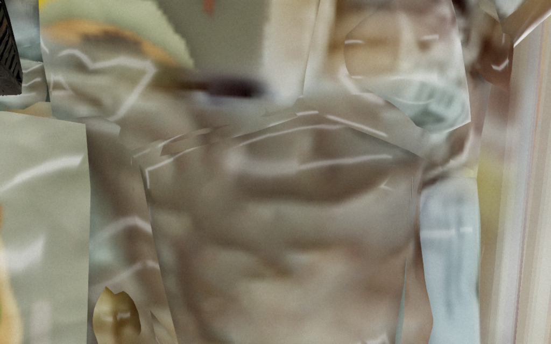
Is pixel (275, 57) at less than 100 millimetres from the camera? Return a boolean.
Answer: False
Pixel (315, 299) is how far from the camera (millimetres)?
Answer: 222 millimetres
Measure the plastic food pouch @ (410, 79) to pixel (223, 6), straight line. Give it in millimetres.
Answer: 65 millimetres
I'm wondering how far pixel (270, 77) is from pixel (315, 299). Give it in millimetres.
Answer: 81 millimetres
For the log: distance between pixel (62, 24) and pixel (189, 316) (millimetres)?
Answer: 107 millimetres
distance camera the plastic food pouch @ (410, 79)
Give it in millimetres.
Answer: 203 millimetres
